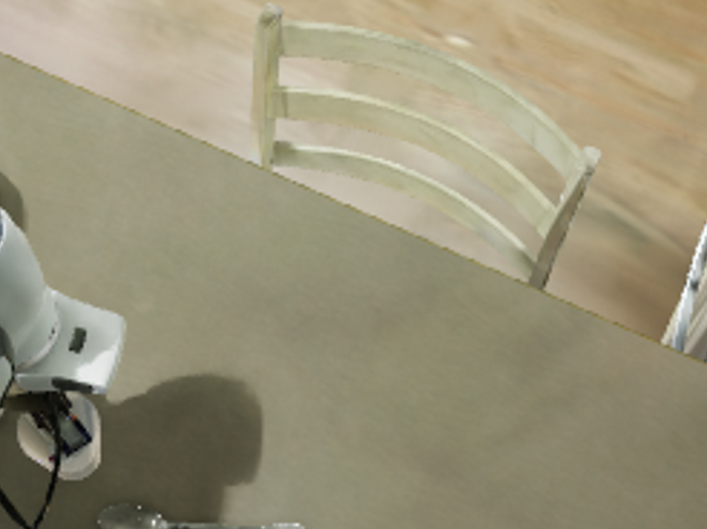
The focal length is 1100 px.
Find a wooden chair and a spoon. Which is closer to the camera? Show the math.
Wooden chair: pixel (326, 38), depth: about 135.3 cm
Spoon: pixel (136, 521), depth: about 109.1 cm
Comparison: 109.1 < 135.3
Answer: spoon
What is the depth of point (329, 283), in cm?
122.0
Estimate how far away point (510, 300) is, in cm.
123.1
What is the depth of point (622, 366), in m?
1.21
